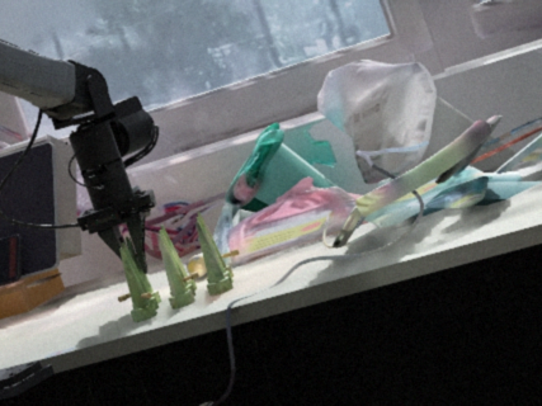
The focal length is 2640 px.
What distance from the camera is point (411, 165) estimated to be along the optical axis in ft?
11.961

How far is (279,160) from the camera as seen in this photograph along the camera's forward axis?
369.3cm

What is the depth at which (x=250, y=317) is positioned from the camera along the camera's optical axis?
3244 mm

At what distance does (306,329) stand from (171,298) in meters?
0.533

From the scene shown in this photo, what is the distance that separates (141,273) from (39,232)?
43.2 centimetres

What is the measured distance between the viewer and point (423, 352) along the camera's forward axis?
12.584 feet

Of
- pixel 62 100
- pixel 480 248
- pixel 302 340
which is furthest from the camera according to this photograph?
pixel 302 340

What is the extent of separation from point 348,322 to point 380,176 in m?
0.297

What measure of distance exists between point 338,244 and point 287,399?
2.024 ft

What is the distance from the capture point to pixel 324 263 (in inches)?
131.90

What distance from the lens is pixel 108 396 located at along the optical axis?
3558 mm

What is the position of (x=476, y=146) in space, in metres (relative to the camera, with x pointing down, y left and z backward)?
(-0.070, -0.256, -3.281)

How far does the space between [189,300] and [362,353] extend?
1.768ft

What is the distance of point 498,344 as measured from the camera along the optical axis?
3789 millimetres

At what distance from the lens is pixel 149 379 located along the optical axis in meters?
3.528

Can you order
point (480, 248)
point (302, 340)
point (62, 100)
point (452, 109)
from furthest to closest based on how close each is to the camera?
point (302, 340), point (452, 109), point (62, 100), point (480, 248)

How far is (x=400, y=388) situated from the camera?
386.4 cm

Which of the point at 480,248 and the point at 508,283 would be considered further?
the point at 508,283

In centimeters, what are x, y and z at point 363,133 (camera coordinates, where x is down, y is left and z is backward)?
(-9.7, -13.0, -368.6)

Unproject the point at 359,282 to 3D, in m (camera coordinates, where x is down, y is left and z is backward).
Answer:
(0.095, -0.107, -3.174)

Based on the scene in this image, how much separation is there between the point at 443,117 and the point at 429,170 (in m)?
0.421

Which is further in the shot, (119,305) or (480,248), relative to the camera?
(119,305)

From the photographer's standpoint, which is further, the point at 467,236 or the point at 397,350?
the point at 397,350
